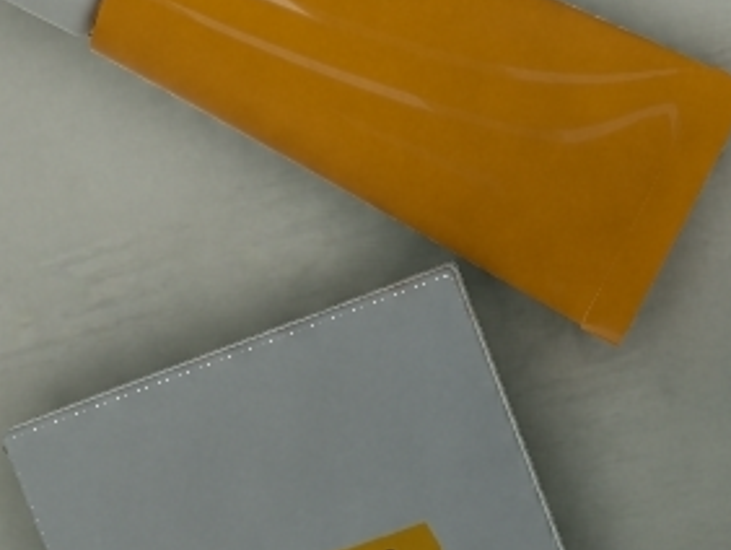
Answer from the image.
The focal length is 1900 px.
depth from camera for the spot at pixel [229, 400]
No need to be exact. 11 inches
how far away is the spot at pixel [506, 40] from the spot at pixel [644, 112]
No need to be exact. 1 inch
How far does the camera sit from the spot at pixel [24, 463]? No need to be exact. 11 inches
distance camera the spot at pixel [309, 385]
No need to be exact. 11 inches
